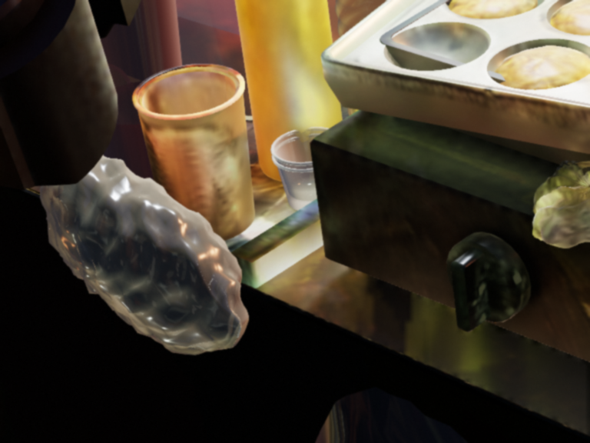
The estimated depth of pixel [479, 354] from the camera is 4.4 ft.
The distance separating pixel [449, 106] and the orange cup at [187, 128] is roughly 0.7 ft.
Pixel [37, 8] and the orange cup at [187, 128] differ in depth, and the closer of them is pixel [37, 8].
